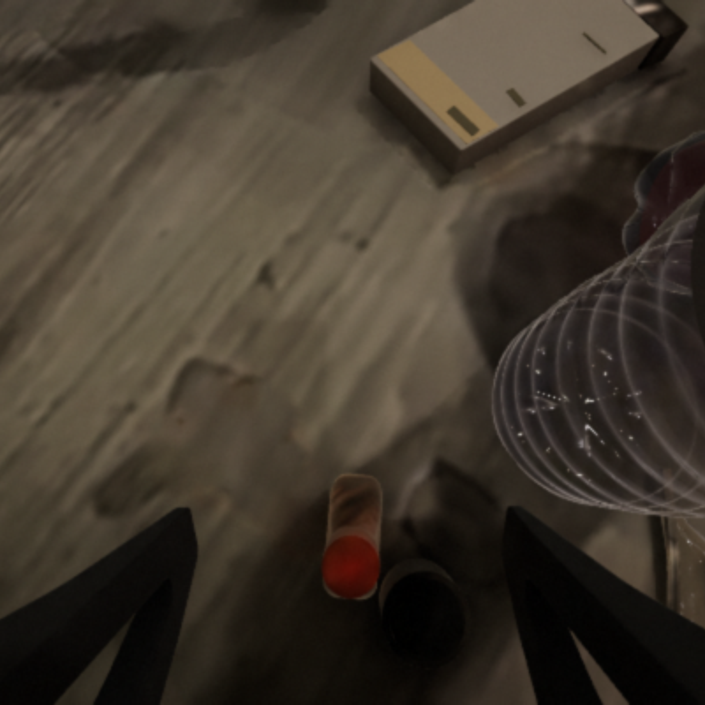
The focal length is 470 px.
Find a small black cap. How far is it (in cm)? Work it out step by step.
Location: (420, 630)
Opposite edges: (382, 620), (468, 605)
Apparent span = √((468 − 382)² + (620 − 605)²) = 87 px
Real span ≈ 2.4 cm
Distance = focal length × real span / apparent span = 470 × 2.4 / 87 = 13.0 cm
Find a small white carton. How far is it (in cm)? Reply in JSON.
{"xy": [582, 44], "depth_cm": 17.4}
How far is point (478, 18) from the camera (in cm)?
17.8
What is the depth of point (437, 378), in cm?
16.2
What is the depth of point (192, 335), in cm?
16.7
